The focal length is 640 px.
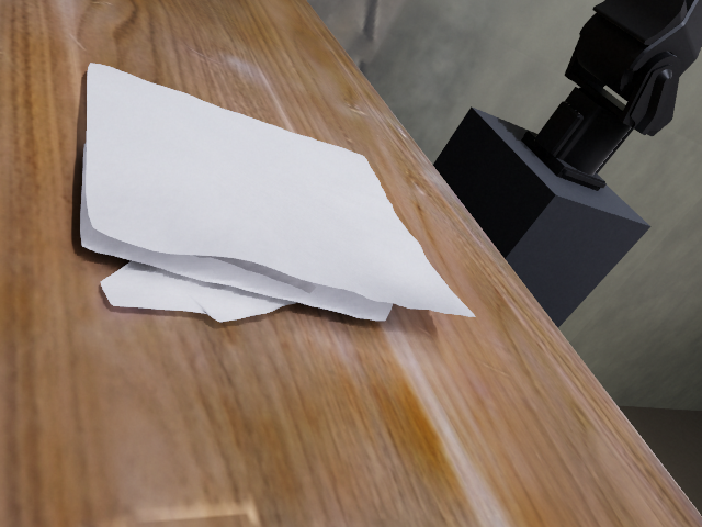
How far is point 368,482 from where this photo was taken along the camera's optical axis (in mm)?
174

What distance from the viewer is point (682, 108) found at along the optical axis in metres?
1.35

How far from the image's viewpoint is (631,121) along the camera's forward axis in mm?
526

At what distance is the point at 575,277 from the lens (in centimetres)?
59.9

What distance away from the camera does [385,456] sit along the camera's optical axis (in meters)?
0.18

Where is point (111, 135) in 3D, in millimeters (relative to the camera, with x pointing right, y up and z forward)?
(-85, 45, 227)

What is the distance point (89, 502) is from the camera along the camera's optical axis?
0.433ft

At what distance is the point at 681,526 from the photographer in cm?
23.3

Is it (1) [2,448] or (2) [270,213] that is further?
(2) [270,213]

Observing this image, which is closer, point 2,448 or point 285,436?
point 2,448

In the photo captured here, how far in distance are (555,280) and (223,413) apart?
1.570 ft

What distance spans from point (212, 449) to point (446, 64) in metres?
1.01

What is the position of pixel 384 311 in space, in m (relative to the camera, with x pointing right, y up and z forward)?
(0.012, -0.018, 0.236)

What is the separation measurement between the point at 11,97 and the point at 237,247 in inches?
4.26

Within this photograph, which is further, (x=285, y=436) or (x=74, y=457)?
(x=285, y=436)

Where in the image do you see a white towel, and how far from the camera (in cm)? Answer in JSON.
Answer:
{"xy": [335, 242], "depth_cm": 24.1}

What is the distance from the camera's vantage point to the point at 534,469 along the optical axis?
215mm

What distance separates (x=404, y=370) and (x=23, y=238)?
0.13m
